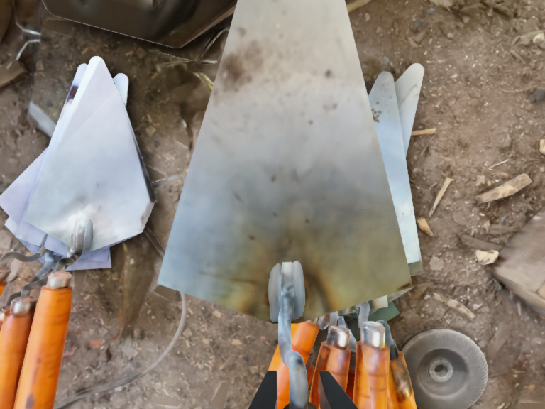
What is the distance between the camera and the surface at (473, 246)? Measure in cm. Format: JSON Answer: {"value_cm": 32.2}
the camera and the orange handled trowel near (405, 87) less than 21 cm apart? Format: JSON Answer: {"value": false}
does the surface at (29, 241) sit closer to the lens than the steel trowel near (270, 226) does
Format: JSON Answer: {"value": false}
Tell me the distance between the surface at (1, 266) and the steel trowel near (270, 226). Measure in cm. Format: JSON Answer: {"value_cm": 30.0}
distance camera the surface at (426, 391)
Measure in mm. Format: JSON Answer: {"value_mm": 321}
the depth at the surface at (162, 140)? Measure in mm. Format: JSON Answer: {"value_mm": 317}
